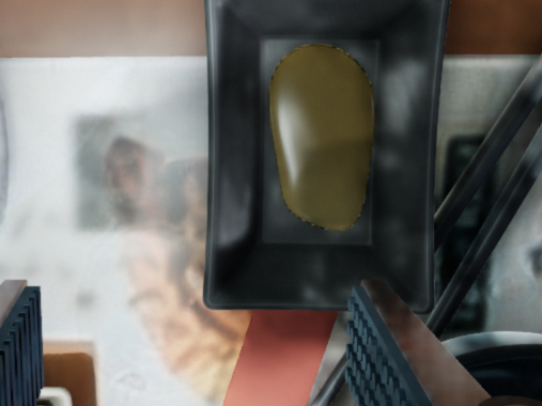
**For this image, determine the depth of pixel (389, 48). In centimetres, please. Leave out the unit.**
24.4

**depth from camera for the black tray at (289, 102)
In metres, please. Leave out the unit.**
0.247

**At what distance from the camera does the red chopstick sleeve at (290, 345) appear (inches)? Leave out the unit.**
10.8

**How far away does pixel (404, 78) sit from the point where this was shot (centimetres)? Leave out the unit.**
24.2

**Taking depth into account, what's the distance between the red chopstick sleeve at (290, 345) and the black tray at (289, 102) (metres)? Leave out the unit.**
0.082

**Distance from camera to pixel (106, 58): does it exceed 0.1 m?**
Yes.

